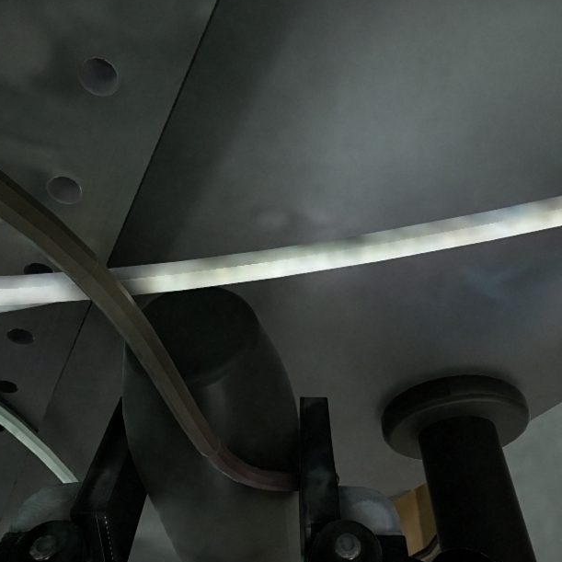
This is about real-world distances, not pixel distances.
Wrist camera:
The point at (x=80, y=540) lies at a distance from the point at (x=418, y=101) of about 104 millimeters.
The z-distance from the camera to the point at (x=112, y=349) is 167 millimeters.
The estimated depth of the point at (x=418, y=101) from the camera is 110 millimeters.
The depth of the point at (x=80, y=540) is 95 millimeters.
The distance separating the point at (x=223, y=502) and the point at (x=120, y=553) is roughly 24 millimeters.
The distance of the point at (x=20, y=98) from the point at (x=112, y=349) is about 93 millimeters.
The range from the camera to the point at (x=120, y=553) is 113 millimeters.
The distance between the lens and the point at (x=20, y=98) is 90 millimeters.
